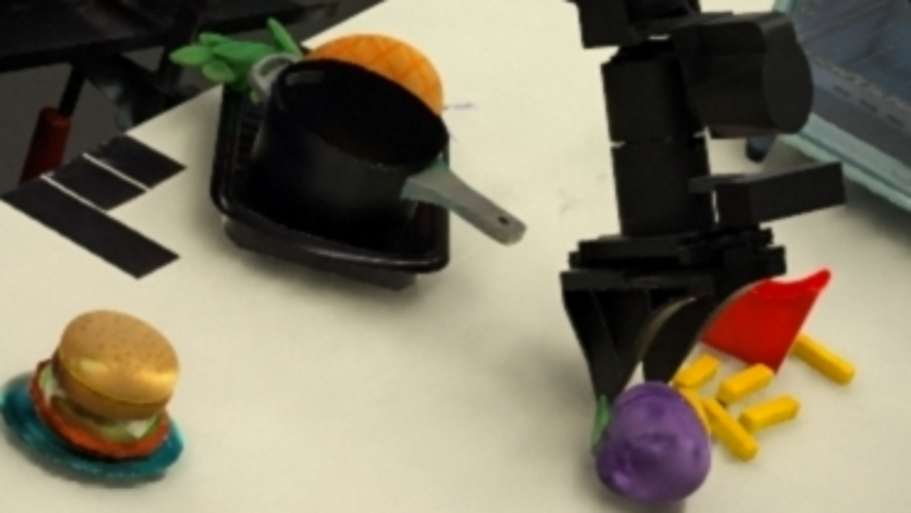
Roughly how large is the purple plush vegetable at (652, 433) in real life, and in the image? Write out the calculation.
True size ≈ 7.3 cm
Edge pixels: (652, 381), (652, 502)
Size in the image = 502 - 381 = 121 px
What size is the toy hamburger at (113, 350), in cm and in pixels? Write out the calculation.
True size ≈ 6.6 cm
Edge pixels: (66, 327), (175, 382)
Size in the image = √((175 - 66)² + (382 - 327)²) = 122 px
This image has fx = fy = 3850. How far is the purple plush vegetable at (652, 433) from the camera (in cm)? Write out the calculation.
Depth = focal length × true size / size in the image = 3850 × 7.3 / 121 = 232.3 cm
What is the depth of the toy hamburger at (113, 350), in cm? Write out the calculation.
Depth = focal length × true size / size in the image = 3850 × 6.6 / 122 = 208.3 cm
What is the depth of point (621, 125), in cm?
225.9
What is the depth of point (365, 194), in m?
2.341
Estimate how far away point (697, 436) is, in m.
2.208
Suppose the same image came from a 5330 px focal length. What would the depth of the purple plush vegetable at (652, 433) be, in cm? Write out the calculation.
Depth = focal length × true size / size in the image = 5330 × 7.3 / 121 = 321.6 cm
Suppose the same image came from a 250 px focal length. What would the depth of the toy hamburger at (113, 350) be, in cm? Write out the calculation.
Depth = focal length × true size / size in the image = 250 × 6.6 / 122 = 13.5 cm
